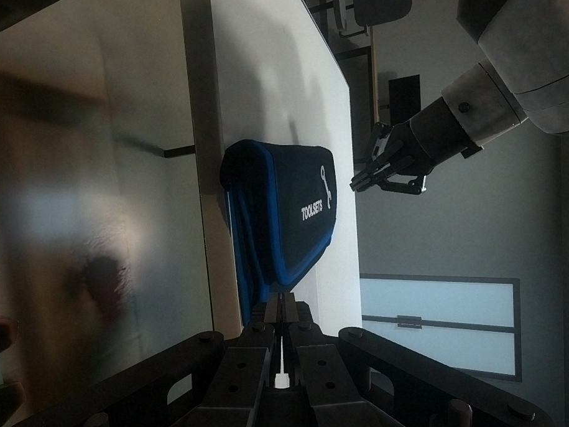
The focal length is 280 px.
[INFO] distance from the surface at (311, 97) to the surface at (311, 299) (centimeters): 33.4
[INFO] the surface at (415, 416) depth estimate (centimeters): 7.9
[INFO] sensor-to-surface at (311, 97) distance (centimeters): 48.2
[INFO] the surface at (209, 324) vs the surface at (425, 393) closest: surface at (425, 393)
